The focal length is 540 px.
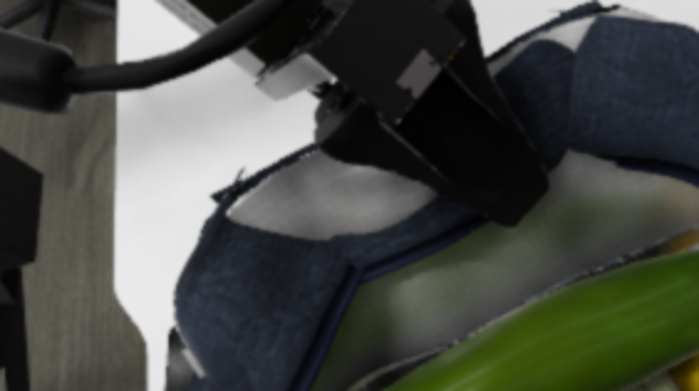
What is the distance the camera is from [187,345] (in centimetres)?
19.1

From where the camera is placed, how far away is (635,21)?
0.17 meters

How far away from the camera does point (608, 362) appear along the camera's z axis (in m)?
0.17

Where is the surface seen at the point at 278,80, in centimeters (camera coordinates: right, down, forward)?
(-1.4, -2.6, 13.9)

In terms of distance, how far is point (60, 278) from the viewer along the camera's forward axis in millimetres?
1476

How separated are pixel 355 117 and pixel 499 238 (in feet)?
0.28

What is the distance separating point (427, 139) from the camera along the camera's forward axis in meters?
0.17

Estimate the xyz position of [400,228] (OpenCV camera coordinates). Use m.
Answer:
(0.020, 0.013, 0.186)

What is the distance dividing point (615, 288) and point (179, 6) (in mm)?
158

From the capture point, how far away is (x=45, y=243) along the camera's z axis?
155.5 centimetres

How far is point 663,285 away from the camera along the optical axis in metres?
0.17

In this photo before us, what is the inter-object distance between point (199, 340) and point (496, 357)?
99 millimetres

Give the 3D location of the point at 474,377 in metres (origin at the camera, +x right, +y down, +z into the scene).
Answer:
(0.044, 0.062, 0.173)

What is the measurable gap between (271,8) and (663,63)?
0.414ft

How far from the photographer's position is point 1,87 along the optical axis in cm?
11.1

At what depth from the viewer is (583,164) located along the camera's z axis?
0.18 meters
